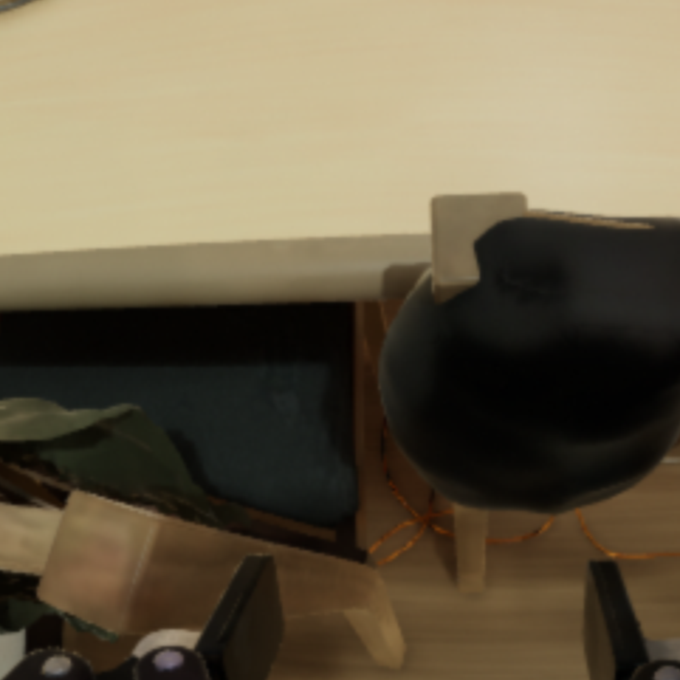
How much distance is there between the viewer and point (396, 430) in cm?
31.1

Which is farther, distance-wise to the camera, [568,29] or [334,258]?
[568,29]

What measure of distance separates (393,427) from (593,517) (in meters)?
0.810

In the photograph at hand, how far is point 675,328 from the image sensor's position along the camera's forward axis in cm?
19.9

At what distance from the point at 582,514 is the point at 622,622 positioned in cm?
97.3

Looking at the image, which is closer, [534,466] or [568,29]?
[534,466]

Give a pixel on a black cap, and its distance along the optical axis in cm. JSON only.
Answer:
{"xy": [627, 308], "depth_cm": 20.3}

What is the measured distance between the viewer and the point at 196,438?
2.175 feet

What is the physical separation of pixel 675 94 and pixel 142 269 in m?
0.317

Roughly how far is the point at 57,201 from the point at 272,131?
0.440 feet

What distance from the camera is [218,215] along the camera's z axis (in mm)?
378

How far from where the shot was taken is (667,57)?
388 mm

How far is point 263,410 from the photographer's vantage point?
665mm

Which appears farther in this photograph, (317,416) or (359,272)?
(317,416)

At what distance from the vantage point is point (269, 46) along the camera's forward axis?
1.434 ft

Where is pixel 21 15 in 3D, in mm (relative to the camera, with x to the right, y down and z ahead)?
(-268, -252, 510)

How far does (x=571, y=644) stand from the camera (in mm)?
930

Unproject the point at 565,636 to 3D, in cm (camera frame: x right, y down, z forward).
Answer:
(30.6, 42.8, 93.7)
